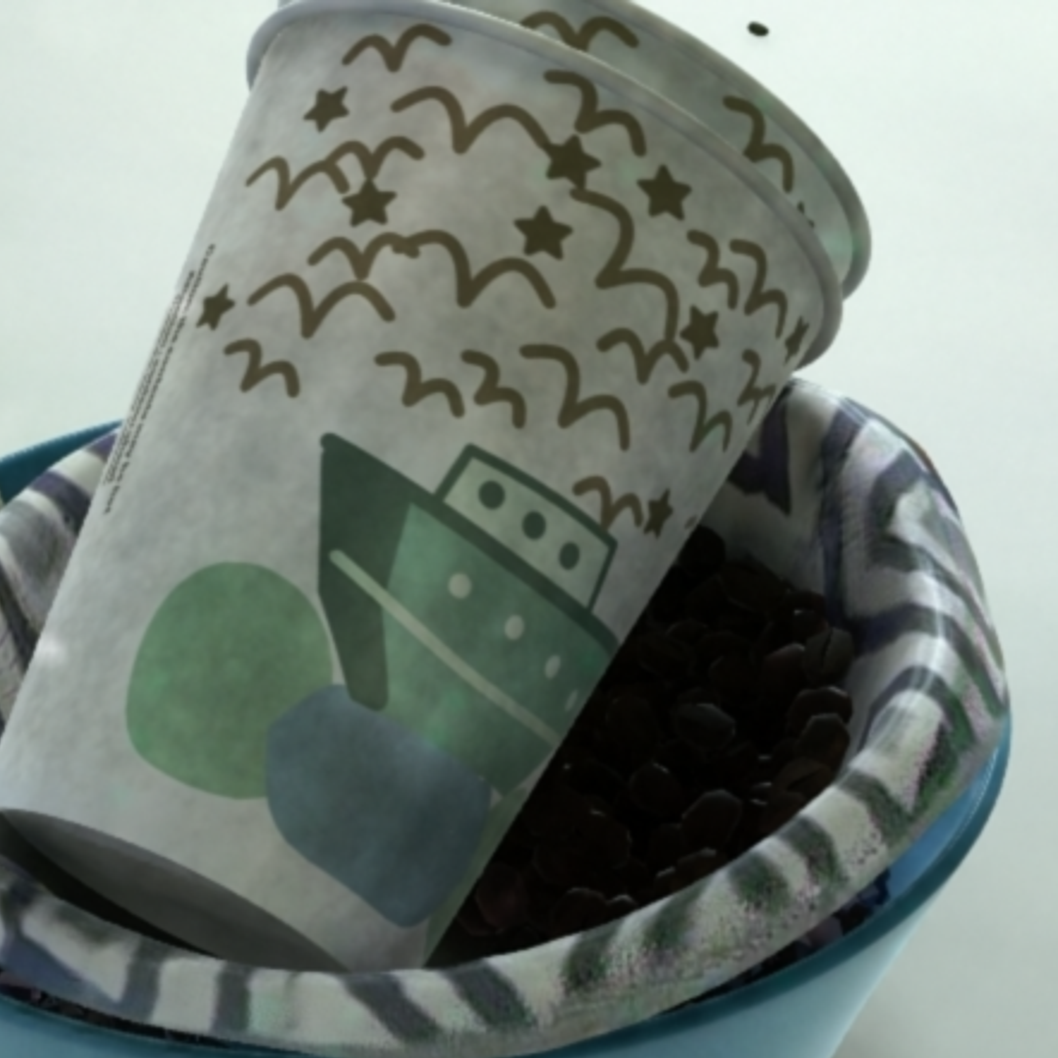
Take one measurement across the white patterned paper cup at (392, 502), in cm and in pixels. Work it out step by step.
Actual size ≈ 7.1 cm
Edges: (129, 407), (651, 596)
Size in pixels = √((651 - 129)² + (596 - 407)²) = 555 px
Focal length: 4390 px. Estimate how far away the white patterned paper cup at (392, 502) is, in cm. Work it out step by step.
Distance = focal length · actual size / size in pixels = 4390 · 7.1 / 555 = 56.2 cm
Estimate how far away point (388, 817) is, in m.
0.543
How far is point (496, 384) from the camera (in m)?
0.548
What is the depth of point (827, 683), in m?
0.589
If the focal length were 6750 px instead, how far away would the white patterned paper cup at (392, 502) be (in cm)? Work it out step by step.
Distance = focal length · actual size / size in pixels = 6750 · 7.1 / 555 = 86.4 cm
